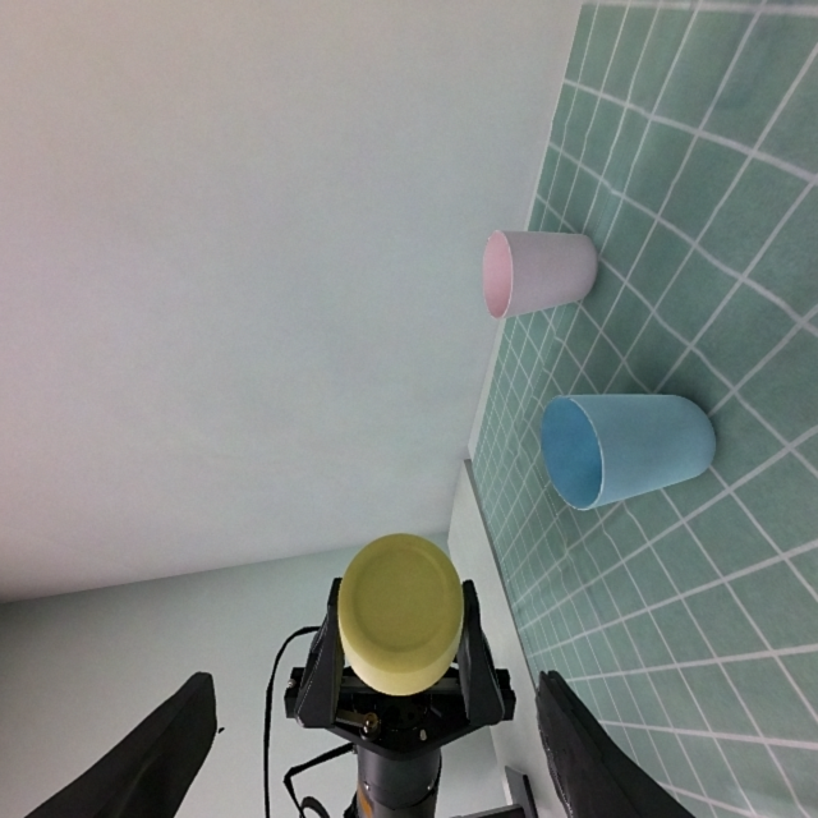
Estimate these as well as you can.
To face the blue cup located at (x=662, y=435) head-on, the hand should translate 16 centimetres to the right and 7 centimetres up.
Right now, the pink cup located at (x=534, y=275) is 29 centimetres from the gripper tips.
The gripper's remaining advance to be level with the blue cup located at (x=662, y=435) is 10 centimetres.
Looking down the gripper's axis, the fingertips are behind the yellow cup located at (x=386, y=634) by 4 centimetres.
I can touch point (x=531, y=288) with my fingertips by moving 11 centimetres to the right, 17 centimetres up and 20 centimetres forward.
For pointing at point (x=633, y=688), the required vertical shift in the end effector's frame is down.
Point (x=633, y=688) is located 35 centimetres from the end effector's fingertips.
